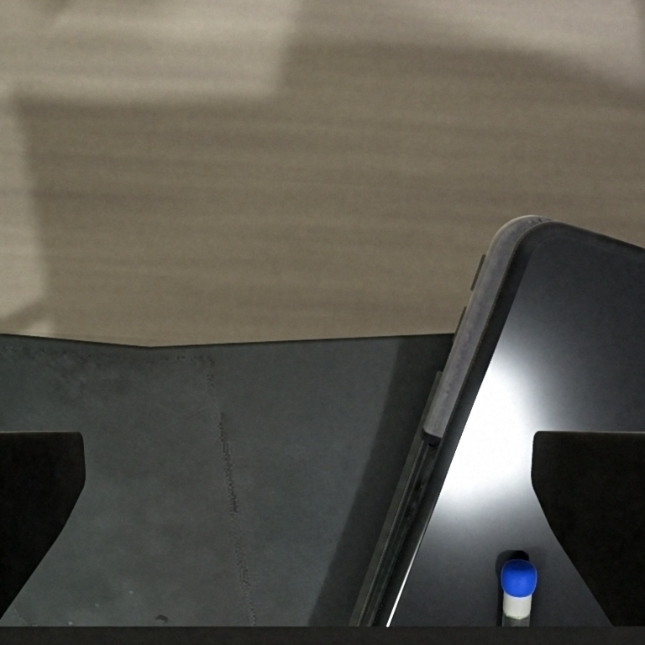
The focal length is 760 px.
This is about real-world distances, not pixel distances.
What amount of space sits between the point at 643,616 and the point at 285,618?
9.06 inches

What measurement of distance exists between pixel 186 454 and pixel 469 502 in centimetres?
10.9

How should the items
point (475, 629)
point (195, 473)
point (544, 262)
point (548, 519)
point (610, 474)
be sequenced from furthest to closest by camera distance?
1. point (195, 473)
2. point (544, 262)
3. point (548, 519)
4. point (610, 474)
5. point (475, 629)

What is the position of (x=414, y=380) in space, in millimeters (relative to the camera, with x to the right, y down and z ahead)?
(35, 22, 291)

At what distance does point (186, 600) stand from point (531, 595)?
5.41 inches

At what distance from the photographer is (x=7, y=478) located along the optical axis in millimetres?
112

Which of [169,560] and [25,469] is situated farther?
[169,560]

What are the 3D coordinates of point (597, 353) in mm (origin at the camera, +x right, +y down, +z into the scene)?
(87, 10, 239)

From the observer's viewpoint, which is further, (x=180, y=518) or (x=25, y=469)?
(x=180, y=518)

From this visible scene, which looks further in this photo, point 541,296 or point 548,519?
point 541,296

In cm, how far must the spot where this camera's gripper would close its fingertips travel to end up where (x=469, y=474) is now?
11.9

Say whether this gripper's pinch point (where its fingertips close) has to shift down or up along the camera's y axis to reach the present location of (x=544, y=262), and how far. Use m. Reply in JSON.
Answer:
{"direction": "up", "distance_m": 0.043}

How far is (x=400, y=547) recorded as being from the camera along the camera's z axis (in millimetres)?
264

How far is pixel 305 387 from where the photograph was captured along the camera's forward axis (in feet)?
0.95

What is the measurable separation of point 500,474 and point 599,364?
47 mm

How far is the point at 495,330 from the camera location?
0.778 feet

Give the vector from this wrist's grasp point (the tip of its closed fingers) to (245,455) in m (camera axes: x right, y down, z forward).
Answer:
(-0.027, 0.027, 0.150)

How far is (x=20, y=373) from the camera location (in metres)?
0.29

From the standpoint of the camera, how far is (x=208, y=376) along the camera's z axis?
289mm

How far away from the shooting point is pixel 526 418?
243 mm

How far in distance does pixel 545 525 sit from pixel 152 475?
14.6 centimetres

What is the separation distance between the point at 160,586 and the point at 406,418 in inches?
4.71

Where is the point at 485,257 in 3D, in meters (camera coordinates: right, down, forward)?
(0.057, -0.023, 0.264)

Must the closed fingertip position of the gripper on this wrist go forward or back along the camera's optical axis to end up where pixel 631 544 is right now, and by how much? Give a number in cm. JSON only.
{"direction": "back", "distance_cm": 3.8}

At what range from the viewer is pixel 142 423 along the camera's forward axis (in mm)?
290

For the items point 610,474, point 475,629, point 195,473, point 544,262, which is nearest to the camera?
point 475,629

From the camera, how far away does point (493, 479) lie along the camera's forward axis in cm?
24.8
